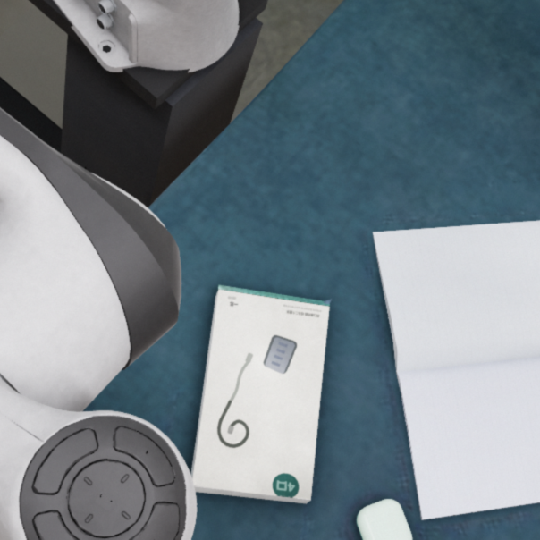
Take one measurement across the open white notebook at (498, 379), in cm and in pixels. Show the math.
Real size ≈ 28.8 cm
Edge pixels: (473, 225), (520, 505)
Size in the image = sqrt((520 - 473)^2 + (505 - 225)^2) = 284 px
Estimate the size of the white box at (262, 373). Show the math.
Real size ≈ 19.4 cm
Edge pixels: (249, 497), (272, 293)
Size in the image = sqrt((272 - 249)^2 + (497 - 293)^2) = 205 px
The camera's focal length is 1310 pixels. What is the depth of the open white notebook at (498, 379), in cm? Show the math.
Depth = focal length * real size / size in the image = 1310 * 28.8 / 284 = 132.8 cm
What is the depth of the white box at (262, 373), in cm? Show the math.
Depth = focal length * real size / size in the image = 1310 * 19.4 / 205 = 124.0 cm
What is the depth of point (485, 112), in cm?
142.5
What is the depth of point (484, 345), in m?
1.310
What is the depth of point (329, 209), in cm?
132.9
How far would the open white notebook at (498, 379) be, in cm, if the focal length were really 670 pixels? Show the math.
Depth = focal length * real size / size in the image = 670 * 28.8 / 284 = 67.9 cm
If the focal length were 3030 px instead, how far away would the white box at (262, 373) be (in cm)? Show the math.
Depth = focal length * real size / size in the image = 3030 * 19.4 / 205 = 286.7 cm
